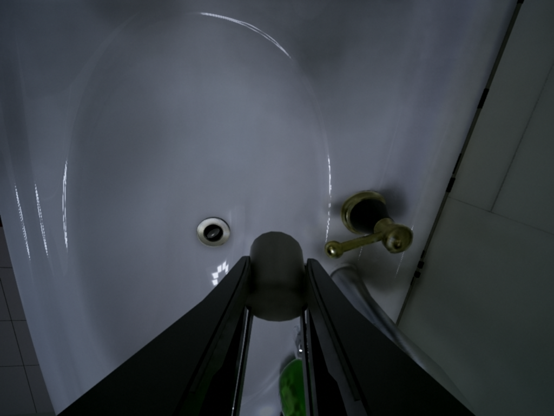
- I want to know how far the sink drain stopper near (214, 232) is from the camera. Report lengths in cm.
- Somewhere near 45.3 cm.
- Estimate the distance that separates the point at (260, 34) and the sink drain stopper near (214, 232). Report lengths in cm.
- About 32.2 cm.
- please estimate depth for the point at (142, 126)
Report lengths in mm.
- Depth: 309 mm.
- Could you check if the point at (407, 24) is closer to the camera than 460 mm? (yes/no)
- Yes
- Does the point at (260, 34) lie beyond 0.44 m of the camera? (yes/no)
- No
